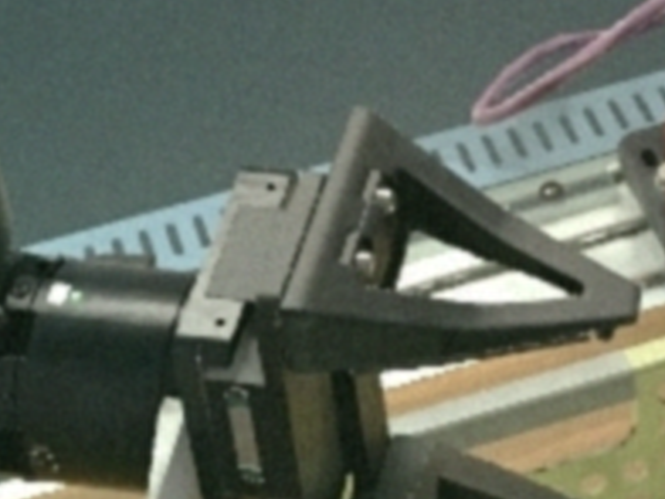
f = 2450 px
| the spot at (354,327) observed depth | 21.6 inches |
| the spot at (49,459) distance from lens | 24.1 inches |
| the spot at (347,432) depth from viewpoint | 25.4 inches |
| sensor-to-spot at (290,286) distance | 21.5 inches |
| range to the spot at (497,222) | 22.7 inches |
